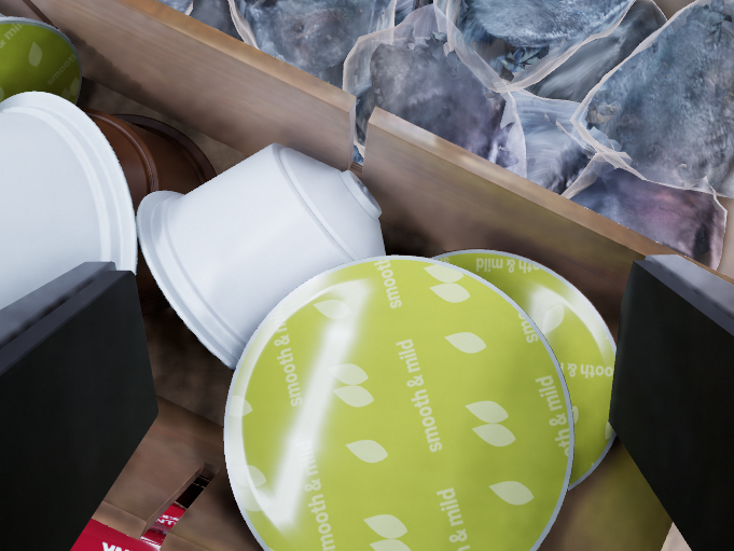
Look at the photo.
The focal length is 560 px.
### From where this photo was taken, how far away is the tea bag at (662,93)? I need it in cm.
10

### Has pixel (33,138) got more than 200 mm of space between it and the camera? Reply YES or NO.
NO.

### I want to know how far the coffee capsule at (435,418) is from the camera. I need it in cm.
9

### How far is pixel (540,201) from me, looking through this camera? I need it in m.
0.09

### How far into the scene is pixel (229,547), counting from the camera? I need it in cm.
8

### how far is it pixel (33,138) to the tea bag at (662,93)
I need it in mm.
108

